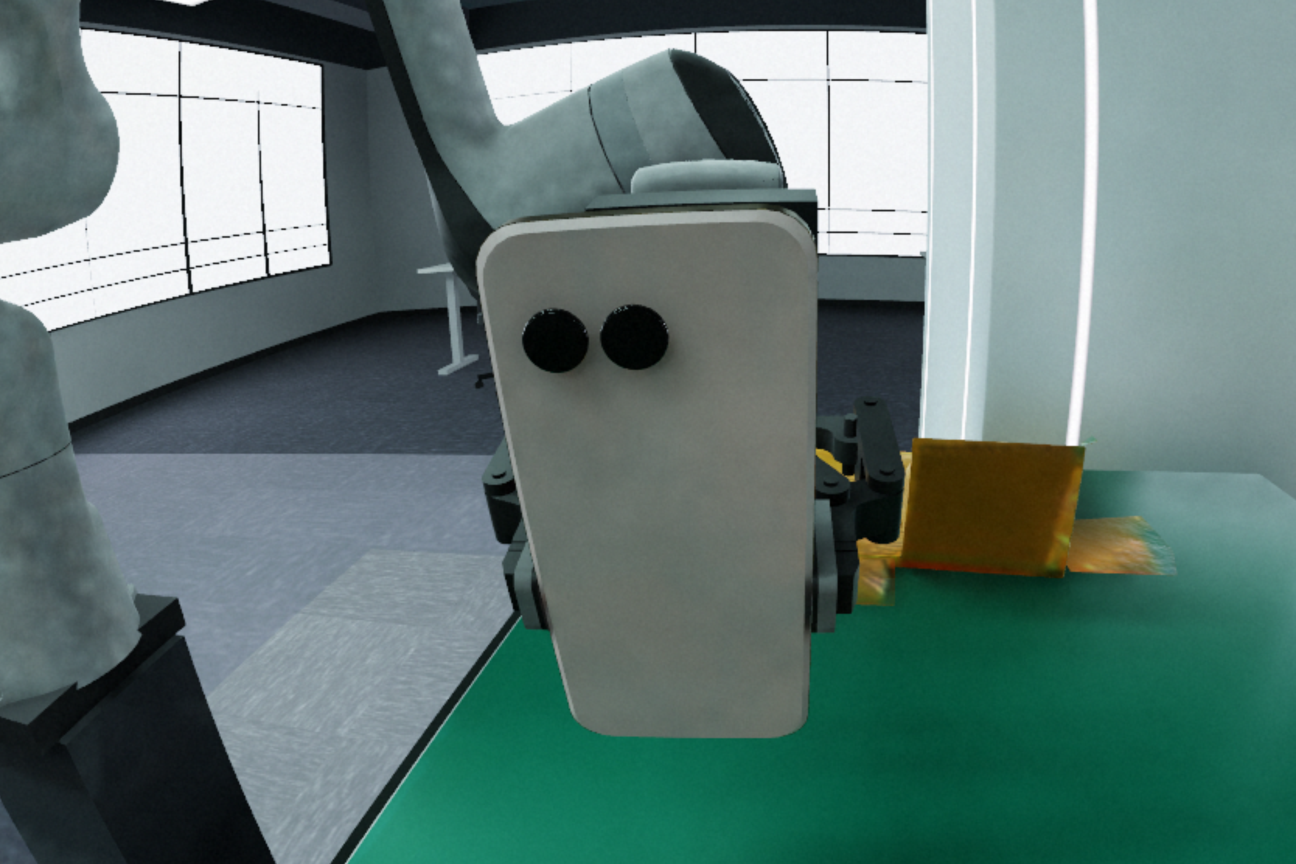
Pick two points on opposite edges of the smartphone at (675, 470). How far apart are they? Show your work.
True size ≈ 7.4 cm
Edge pixels: (512, 470), (815, 470)
Size in pixels = 815 - 512 = 303 px
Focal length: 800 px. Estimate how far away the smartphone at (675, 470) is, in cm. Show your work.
Depth = focal length * true size / size in pixels = 800 * 7.4 / 303 = 19.5 cm
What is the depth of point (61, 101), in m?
0.306
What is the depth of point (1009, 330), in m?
0.856
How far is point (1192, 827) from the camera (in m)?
0.341
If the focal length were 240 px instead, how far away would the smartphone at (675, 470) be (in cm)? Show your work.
Depth = focal length * true size / size in pixels = 240 * 7.4 / 303 = 5.9 cm
